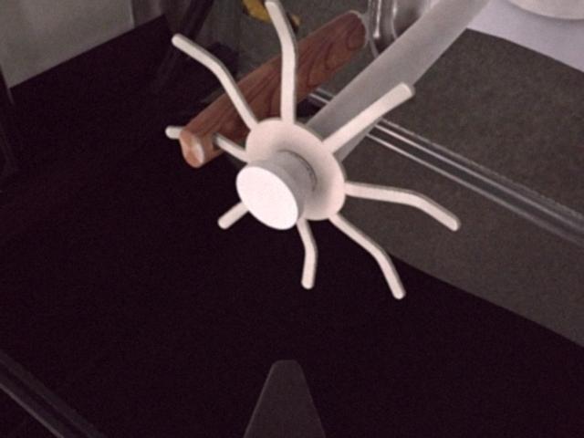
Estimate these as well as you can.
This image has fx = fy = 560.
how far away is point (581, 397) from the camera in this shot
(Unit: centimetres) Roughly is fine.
145 cm from the camera.

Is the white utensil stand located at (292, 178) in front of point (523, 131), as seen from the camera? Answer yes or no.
Yes.

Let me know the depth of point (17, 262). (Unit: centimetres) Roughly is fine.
Depth: 144 cm.

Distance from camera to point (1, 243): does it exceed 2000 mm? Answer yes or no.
No.

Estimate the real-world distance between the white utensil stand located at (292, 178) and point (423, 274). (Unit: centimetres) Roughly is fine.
My estimate is 161 cm.

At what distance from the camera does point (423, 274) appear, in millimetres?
Its depth is about 1724 mm.

